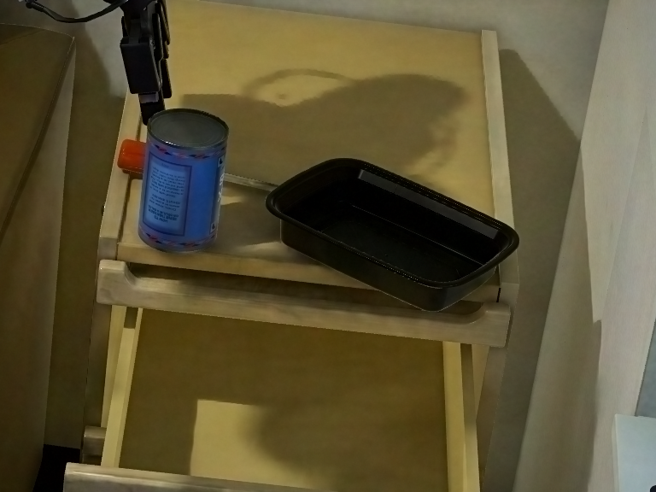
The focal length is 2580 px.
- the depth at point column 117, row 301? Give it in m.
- 2.39 meters
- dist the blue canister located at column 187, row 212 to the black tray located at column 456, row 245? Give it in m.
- 0.26 meters
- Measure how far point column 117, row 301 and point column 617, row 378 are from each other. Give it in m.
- 0.47 meters
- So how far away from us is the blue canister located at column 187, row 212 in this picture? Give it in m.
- 2.35 meters
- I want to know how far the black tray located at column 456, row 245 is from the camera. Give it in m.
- 2.43 meters
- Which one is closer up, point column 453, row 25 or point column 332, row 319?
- point column 332, row 319
